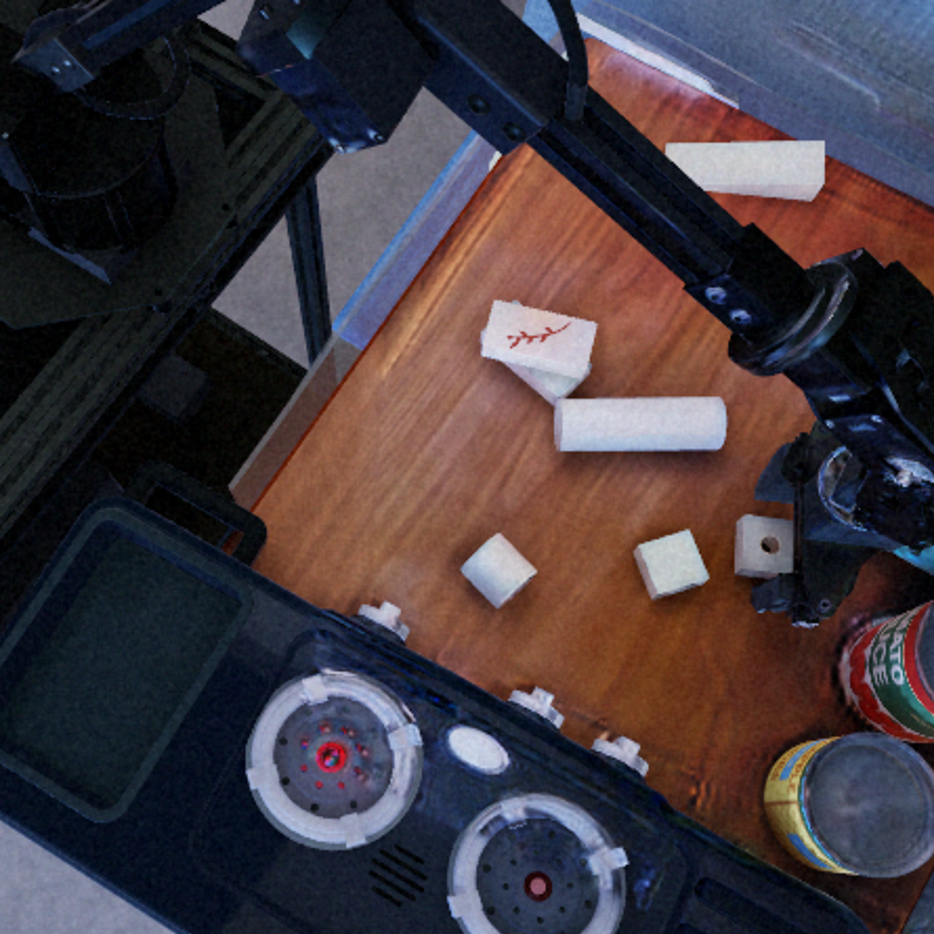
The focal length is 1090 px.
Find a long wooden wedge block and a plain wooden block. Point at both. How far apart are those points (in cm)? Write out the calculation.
Long wooden wedge block: at (741, 171), depth ≈ 66.2 cm
Plain wooden block: at (657, 565), depth ≈ 59.2 cm
Gap in the image plane ≈ 24.7 cm
Depth gap = 66.2 − 59.2 = 7.0 cm
Total distance = √(gap in the image plane² + depth gap²) = √(24.7² + 7.0²) = 25.7 cm
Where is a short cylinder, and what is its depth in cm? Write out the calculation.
Position in the image: (498, 565)
Opposite edges: (478, 549), (517, 591)
Span in the image = √((517 − 478)² + (591 − 549)²) = 57 px
True span ≈ 3.1 cm
Distance = focal length × true span ÷ span in the image = 1090 × 3.1 ÷ 57 = 59.3 cm
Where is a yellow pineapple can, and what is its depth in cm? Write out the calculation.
Position in the image: (867, 777)
Opposite edges: (855, 733), (855, 875)
Span in the image = 875 − 733 = 142 px
True span ≈ 6.5 cm
Distance = focal length × true span ÷ span in the image = 1090 × 6.5 ÷ 142 = 49.9 cm
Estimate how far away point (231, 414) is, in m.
1.201
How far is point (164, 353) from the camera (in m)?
0.695
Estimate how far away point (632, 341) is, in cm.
64.6
